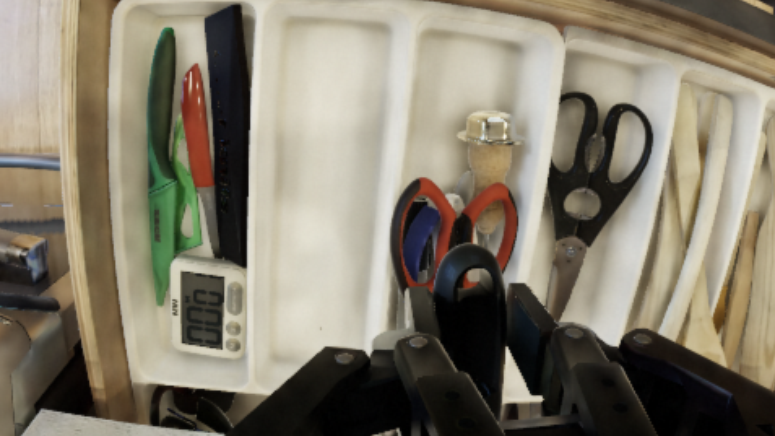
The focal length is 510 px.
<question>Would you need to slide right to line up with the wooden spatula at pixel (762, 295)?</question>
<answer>yes</answer>
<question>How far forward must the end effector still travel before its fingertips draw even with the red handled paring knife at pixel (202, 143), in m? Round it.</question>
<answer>0.19 metres along the approach axis.</answer>
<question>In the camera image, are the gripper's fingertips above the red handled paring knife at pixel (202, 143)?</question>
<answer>No.</answer>
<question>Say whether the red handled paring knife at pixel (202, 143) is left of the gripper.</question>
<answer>yes</answer>
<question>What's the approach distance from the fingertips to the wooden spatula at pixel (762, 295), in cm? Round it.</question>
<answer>The wooden spatula at pixel (762, 295) is 18 centimetres ahead.</answer>
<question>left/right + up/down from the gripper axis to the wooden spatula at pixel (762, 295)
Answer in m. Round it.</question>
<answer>In the gripper's frame, pointing the fingers straight at the wooden spatula at pixel (762, 295) calls for a shift of 0.33 metres to the right and 0.08 metres down.</answer>
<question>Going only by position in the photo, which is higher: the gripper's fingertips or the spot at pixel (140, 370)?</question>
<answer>The gripper's fingertips are higher in the photo.</answer>
